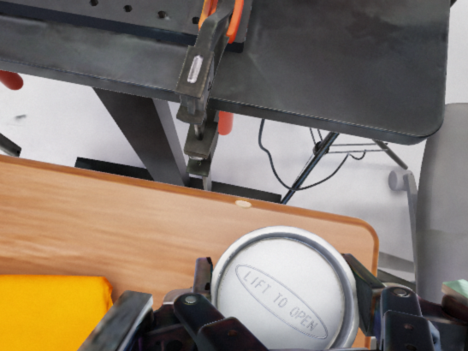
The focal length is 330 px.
Check whether the black orange clamp at 212,48 lies right of the TCP.

no

Need depth of the black orange clamp at 212,48 from the camera. Report lengths in cm. Roughly is fine. Leave out the unit.

22

What is the vertical displacement of the black orange clamp at 212,48 from the gripper axis in the gripper's own frame? Report lengths in cm. Roughly is fine.

12 up

